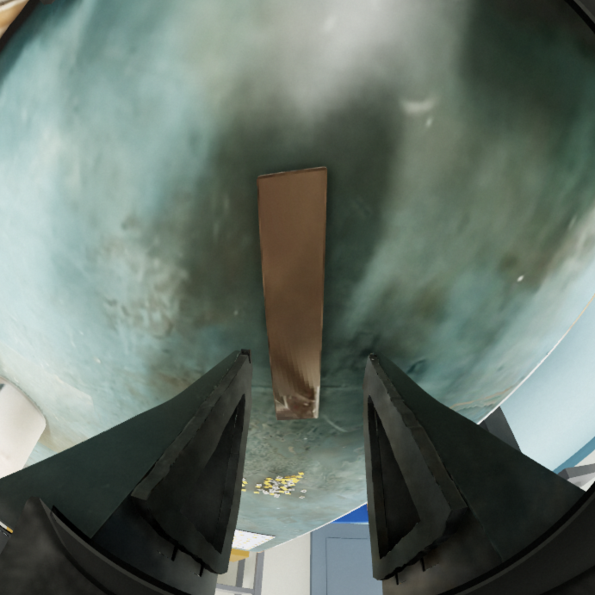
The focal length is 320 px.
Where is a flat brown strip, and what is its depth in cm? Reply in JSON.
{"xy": [290, 246], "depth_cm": 8.7}
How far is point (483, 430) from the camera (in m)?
0.045
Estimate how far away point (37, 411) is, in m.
0.139
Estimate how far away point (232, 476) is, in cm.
6.9
